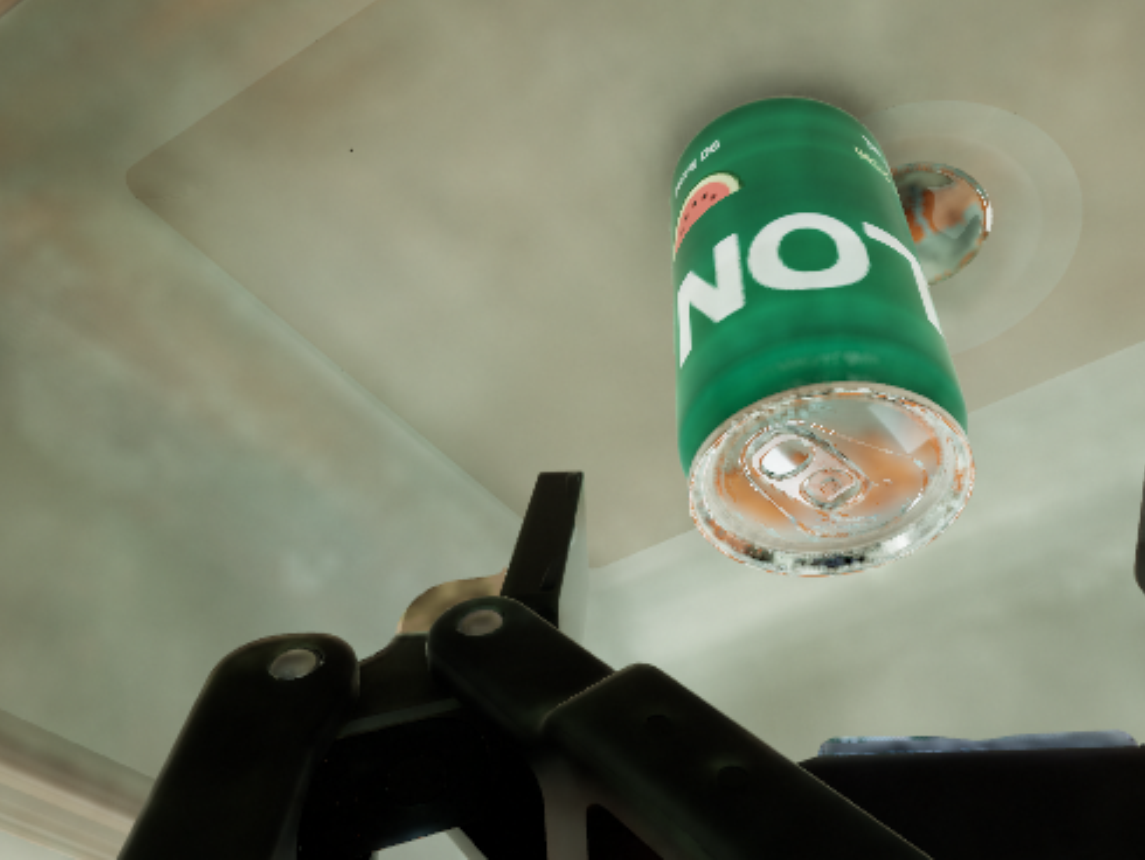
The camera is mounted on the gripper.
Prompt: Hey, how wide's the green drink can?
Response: Approx. 0.052 meters.

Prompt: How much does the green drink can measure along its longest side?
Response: Approx. 0.110 meters.

